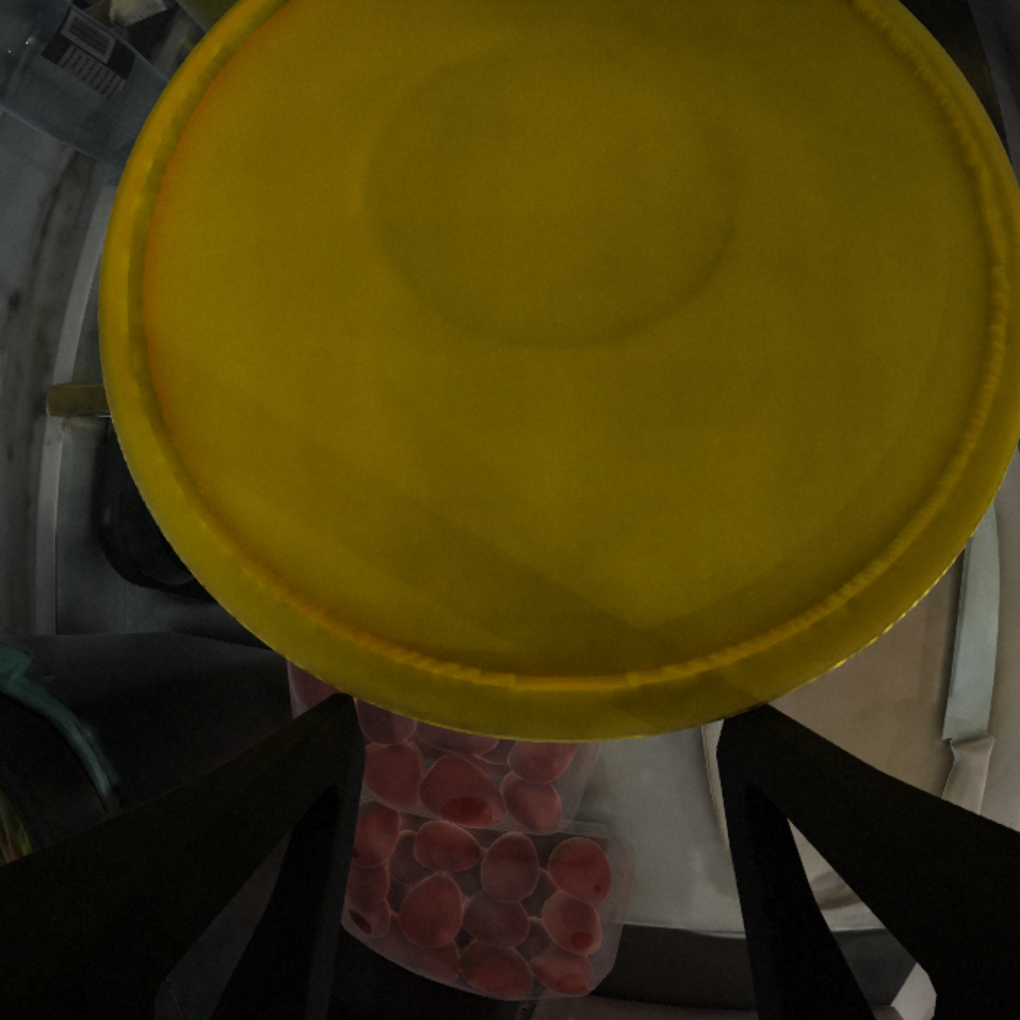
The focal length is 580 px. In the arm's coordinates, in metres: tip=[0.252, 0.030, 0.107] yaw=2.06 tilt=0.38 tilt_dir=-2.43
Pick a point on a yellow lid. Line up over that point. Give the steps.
Yellow lid: pixel (539, 409)
Spot straight below the gripper: (566, 602)
Gap right in the picture: about 0.000 m
Gap up in the picture: about 0.049 m
Picture right, in the arm's axes = (cos(yaw), sin(yaw)) = (cos(2.06), sin(2.06)) = (-0.470, 0.883)
Picture up, in the arm's axes = (-sin(yaw), cos(yaw)) = (-0.883, -0.470)
Move = gap right * picture right + gap up * picture up = 0.000 * (-0.470, 0.883) + 0.049 * (-0.883, -0.470) = (-0.043, -0.023) m
Goal = tip + move = (0.252, 0.030) + (-0.043, -0.023) = (0.209, 0.007) m
Distance to move = sqrt((-0.043)^2 + (-0.023)^2) = 0.049 m
Lined up to begin with (within 0.02 m)? 0.049 >= 0.02, so no
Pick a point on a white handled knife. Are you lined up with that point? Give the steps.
White handled knife: pixel (974, 770)
Spot straight below the gripper: (566, 602)
Gap right in the picture: about 0.234 m
Gap up in the picture: about -0.107 m
Picture right, in the arm's axes = (cos(yaw), sin(yaw)) = (cos(2.06), sin(2.06)) = (-0.470, 0.883)
Picture up, in the arm's axes = (-sin(yaw), cos(yaw)) = (-0.883, -0.470)
Move = gap right * picture right + gap up * picture up = 0.234 * (-0.470, 0.883) + (-0.107) * (-0.883, -0.470) = (-0.015, 0.257) m
Goal = tip + move = (0.252, 0.030) + (-0.015, 0.257) = (0.237, 0.287) m
Distance to move = sqrt((-0.015)^2 + 0.257^2) = 0.257 m
Lined up (within 0.02 m)? 0.257 >= 0.02, so no
